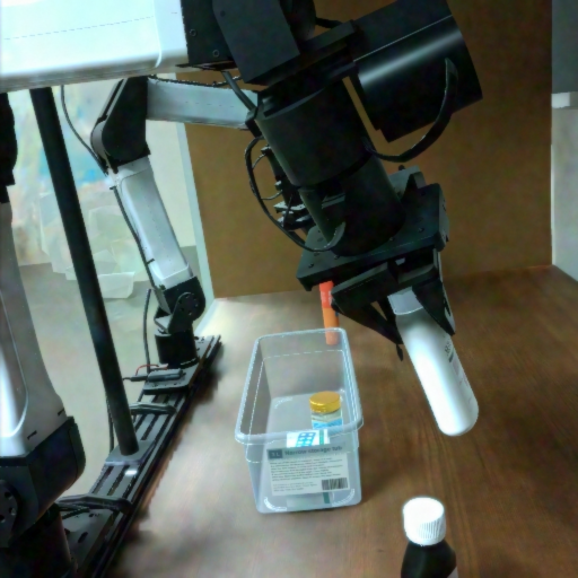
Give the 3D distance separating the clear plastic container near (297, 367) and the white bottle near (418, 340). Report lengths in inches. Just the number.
20.0
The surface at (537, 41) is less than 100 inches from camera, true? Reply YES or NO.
YES
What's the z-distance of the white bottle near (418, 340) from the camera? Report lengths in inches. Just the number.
17.6
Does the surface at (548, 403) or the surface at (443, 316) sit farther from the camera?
surface at (548, 403)
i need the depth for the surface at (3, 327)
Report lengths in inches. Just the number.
18.2
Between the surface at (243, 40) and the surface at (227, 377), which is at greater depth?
surface at (227, 377)
